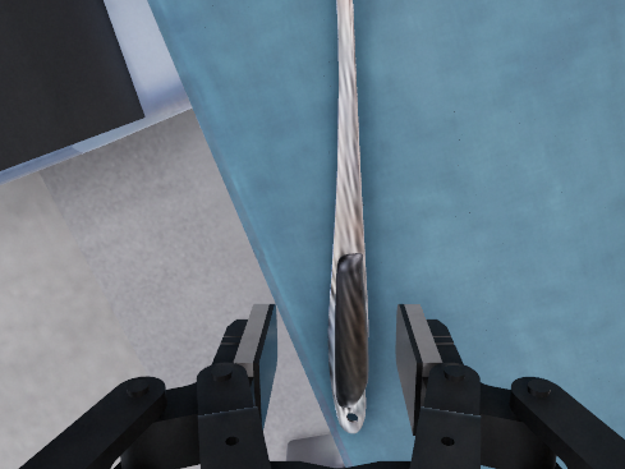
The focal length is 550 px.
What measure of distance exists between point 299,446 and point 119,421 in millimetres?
1098

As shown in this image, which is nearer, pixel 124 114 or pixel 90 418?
pixel 90 418

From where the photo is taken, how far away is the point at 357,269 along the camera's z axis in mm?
230

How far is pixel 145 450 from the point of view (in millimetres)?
129

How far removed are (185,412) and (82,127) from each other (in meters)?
0.430

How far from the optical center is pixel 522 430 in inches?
4.92

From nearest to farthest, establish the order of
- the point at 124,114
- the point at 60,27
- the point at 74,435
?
the point at 74,435, the point at 60,27, the point at 124,114

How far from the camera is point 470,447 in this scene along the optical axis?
0.103 meters

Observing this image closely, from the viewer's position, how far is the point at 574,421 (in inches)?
4.59

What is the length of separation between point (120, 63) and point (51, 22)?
0.447ft

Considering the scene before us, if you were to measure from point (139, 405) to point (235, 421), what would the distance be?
0.087 ft

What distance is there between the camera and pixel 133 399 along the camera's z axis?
12.7cm

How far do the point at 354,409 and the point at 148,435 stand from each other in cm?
14.8

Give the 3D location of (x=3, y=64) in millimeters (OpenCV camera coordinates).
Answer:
(-222, -123, 403)

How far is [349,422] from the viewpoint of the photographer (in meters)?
0.263

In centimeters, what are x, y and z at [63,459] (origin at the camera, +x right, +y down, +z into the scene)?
(-4.8, 4.3, 11.0)

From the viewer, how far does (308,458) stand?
3.634ft

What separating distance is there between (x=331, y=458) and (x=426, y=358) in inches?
40.71

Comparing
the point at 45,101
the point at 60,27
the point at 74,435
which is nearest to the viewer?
the point at 74,435

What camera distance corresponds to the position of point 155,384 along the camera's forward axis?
0.133 metres

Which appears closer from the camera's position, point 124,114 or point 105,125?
point 105,125

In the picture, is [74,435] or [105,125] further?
[105,125]

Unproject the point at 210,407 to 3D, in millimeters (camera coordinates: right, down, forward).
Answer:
(-22, 38, 124)
